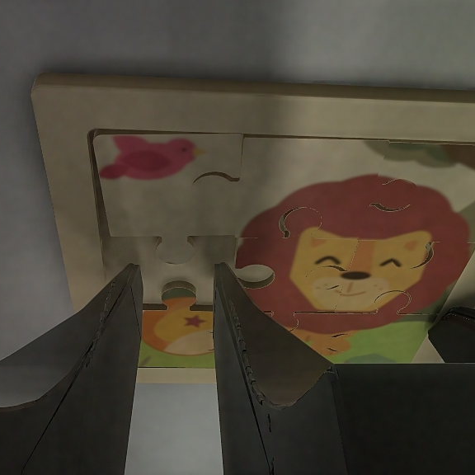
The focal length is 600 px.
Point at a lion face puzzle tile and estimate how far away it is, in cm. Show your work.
Position in the image: (435, 286)
Opposite edges: (306, 275), (459, 278)
Size in pixels = √((459 - 306)² + (278 - 275)²) = 153 px
True size ≈ 4.0 cm
Distance = focal length × true size / size in pixels = 600 × 4.0 / 153 = 15.7 cm
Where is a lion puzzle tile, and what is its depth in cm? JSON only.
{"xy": [317, 323], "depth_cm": 17.0}
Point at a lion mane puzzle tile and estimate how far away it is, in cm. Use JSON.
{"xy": [435, 170], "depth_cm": 12.8}
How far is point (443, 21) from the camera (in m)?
0.108
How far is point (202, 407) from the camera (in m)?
0.216
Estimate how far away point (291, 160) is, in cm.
12.5
